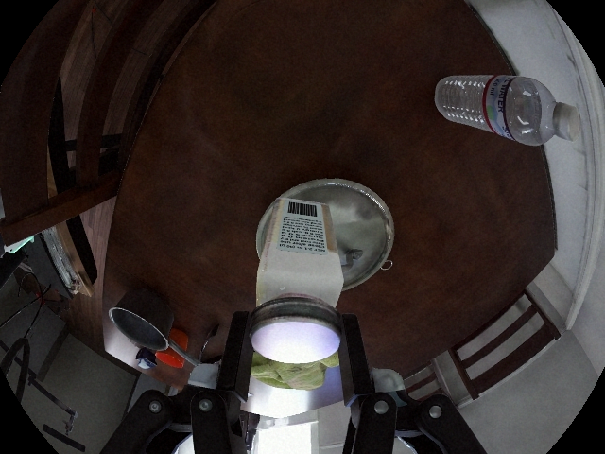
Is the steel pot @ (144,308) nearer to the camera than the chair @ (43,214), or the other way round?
the chair

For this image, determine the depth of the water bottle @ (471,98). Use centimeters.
16.3 cm

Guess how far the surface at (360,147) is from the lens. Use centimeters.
27.8 cm

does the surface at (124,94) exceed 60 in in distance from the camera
nope

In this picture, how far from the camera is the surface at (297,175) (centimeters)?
29.8 cm

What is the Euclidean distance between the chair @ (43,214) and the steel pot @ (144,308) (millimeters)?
269 mm

